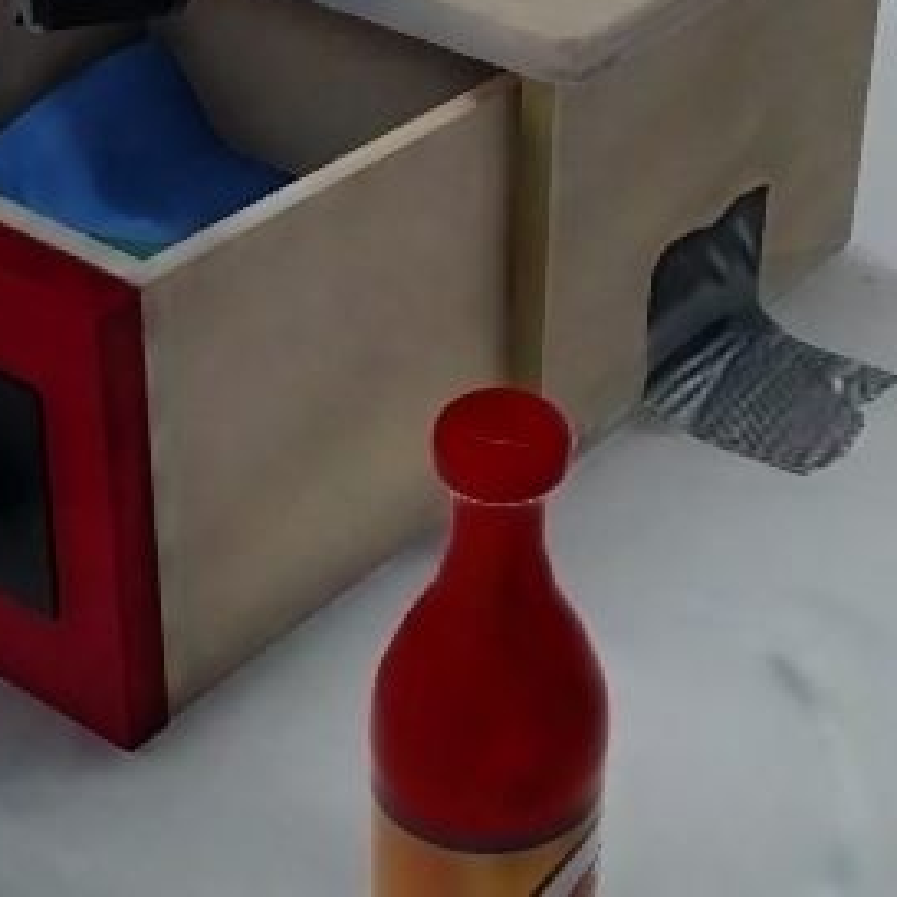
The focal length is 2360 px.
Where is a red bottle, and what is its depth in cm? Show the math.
Position in the image: (468, 757)
Edges: (391, 642), (591, 642)
Size in pixels = 591 − 391 = 200 px
True size ≈ 2.7 cm
Depth = focal length × true size ÷ size in pixels = 2360 × 2.7 ÷ 200 = 31.9 cm
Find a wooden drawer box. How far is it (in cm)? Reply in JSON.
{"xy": [708, 80], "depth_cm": 48.1}
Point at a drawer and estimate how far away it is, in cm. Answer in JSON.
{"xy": [110, 461], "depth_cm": 37.3}
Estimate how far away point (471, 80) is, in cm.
45.8
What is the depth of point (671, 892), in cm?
38.5
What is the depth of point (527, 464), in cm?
29.5
